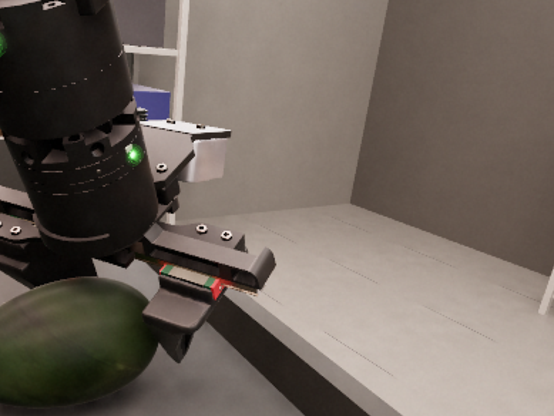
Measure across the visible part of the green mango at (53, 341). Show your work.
Actual span ~ 6.0 cm
Edges: (41, 285), (67, 405)
Apparent span = sqrt((67 - 41)**2 + (405 - 285)**2) = 123 px
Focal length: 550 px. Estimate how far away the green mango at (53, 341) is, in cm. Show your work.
Distance = focal length * actual span / apparent span = 550 * 6.0 / 123 = 26.8 cm
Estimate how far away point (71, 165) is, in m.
0.217
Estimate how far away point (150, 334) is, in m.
0.282
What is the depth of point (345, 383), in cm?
27.8
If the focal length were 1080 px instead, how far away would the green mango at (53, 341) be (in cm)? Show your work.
Distance = focal length * actual span / apparent span = 1080 * 6.0 / 123 = 52.7 cm
